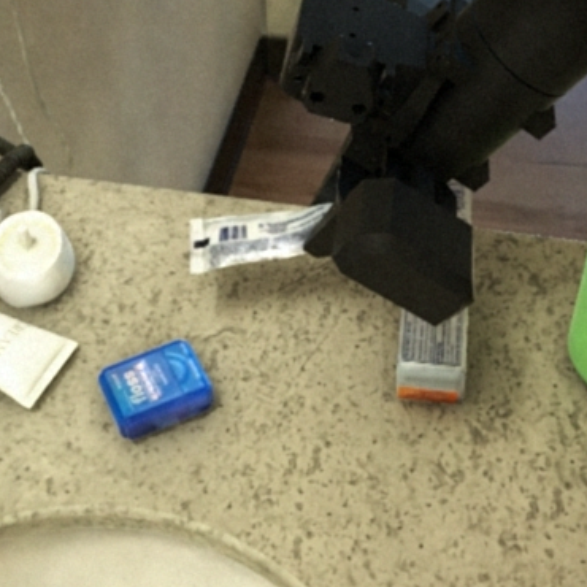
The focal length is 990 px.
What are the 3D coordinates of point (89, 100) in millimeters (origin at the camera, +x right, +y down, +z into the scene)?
(-237, -224, 1131)

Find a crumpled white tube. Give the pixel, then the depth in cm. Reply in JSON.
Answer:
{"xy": [211, 248], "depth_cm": 52.7}

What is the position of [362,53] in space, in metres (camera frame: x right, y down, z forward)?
(0.028, -0.100, 0.406)

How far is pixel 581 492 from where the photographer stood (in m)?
0.481

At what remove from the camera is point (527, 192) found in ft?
6.066

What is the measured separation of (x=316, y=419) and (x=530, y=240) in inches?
7.08

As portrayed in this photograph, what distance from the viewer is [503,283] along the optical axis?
56.9 cm

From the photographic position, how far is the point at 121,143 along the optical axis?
1.263m

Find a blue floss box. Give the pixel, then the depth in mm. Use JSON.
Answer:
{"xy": [170, 375], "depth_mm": 508}

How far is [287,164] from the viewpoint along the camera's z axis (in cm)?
191.3

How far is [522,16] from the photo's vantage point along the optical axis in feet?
1.282

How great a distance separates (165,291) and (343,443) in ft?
0.467

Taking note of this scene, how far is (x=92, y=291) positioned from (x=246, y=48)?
4.695 feet

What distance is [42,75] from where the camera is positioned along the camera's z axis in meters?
0.991

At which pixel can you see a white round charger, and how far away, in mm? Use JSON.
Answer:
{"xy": [27, 275], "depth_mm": 543}

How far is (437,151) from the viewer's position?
1.438ft

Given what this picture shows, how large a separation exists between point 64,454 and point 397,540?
6.70 inches
